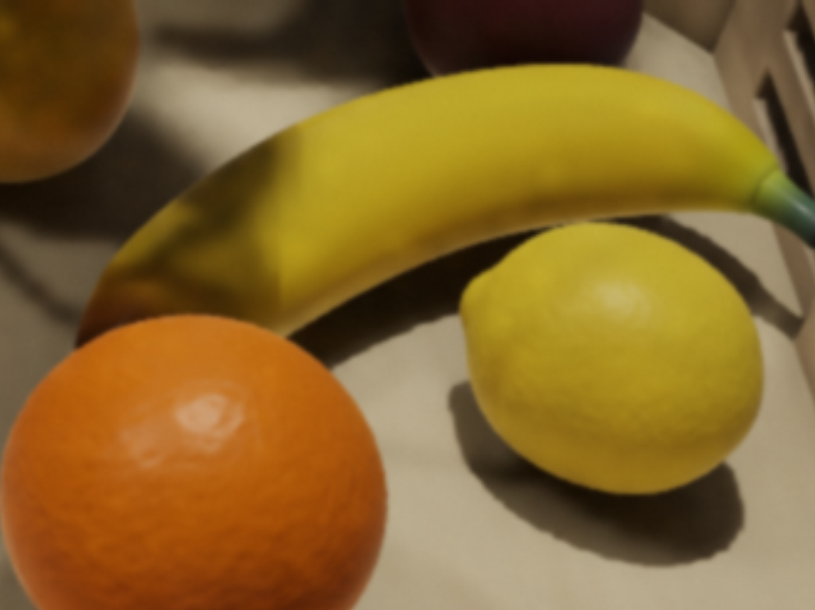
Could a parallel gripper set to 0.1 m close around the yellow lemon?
yes
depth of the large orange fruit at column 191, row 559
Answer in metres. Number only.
0.871
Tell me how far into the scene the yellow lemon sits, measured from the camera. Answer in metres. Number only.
0.955
